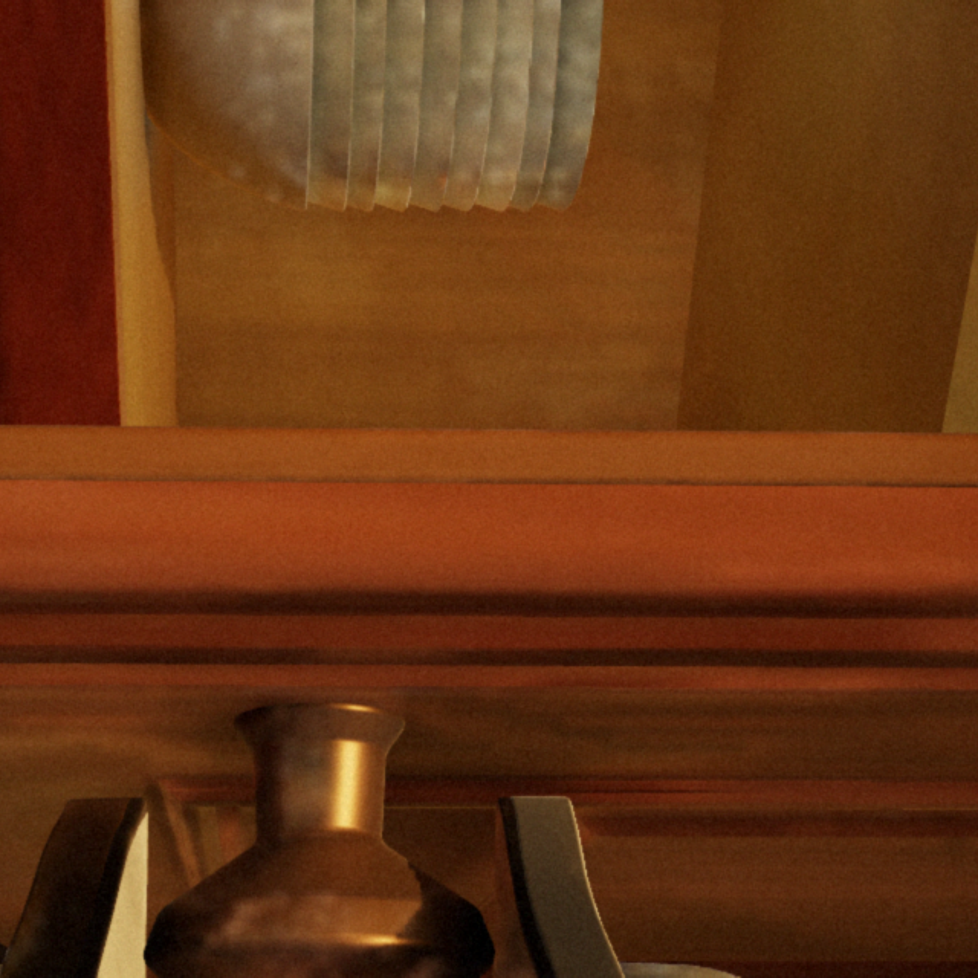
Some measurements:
(1) Please say whether the bowl located at (477, 34) lies to the right of the robot's hand. Write 1 for yes and 0 for no.
Solution: 1
(2) In the wrist camera, up or down from the end effector centerline, how far is the bowl located at (477, 34) (mm)?
Solution: up: 81
(3) If the gripper moves 800 mm in the direction it points, is it still short of the bowl located at (477, 34), or not? Write 1 for yes and 0 for no.
Solution: 0
